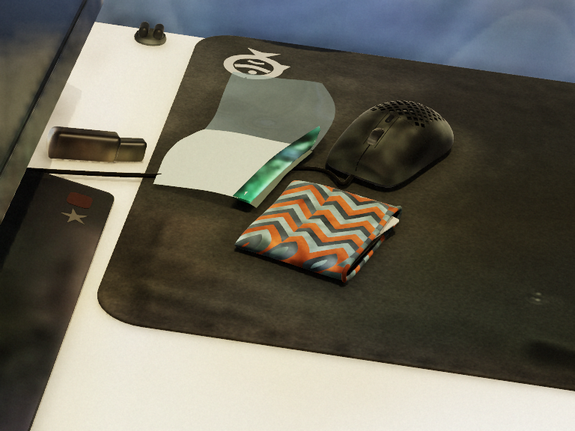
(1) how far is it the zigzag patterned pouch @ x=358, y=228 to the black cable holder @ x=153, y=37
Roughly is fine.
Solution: Around 34 cm
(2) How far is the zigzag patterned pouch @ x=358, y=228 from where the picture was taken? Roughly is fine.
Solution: Around 102 cm
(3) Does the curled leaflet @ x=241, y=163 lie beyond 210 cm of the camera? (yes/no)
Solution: No
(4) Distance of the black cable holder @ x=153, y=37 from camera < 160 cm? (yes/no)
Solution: Yes
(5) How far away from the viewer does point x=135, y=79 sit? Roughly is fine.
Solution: Around 122 cm
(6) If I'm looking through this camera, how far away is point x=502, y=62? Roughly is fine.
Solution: Around 137 cm
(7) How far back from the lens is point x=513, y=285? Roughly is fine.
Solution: Around 100 cm
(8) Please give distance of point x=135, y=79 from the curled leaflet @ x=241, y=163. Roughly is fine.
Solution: Around 17 cm
